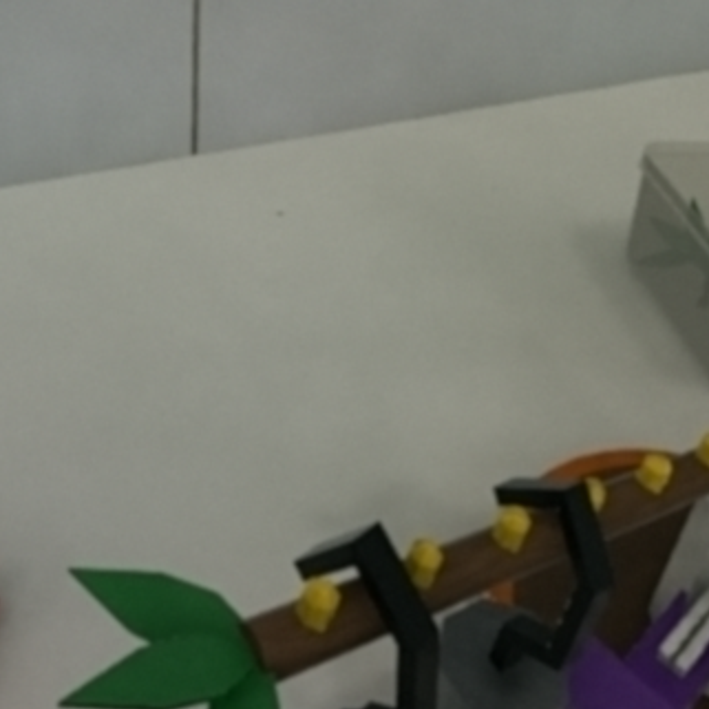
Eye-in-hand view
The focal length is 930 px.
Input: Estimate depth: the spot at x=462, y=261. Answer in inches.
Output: 18.5 in
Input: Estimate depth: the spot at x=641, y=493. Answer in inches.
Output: 7.4 in
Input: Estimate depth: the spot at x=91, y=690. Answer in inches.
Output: 5.0 in
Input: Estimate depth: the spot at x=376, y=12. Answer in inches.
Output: 20.1 in
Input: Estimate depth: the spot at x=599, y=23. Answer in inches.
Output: 23.6 in
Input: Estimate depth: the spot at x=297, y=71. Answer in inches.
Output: 20.2 in
